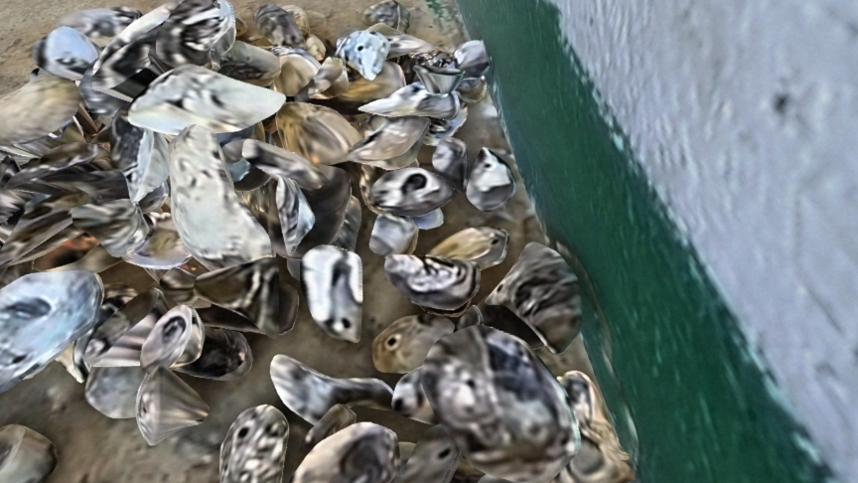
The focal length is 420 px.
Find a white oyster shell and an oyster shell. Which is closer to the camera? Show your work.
White oyster shell: at (30, 305), depth ≈ 19.1 cm
Oyster shell: at (502, 377), depth ≈ 16.4 cm
Comparison: 16.4 < 19.1
Answer: oyster shell
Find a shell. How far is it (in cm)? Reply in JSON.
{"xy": [435, 463], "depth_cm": 16.0}
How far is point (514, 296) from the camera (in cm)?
19.0
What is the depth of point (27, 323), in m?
0.19
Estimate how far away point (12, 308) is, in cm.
18.9
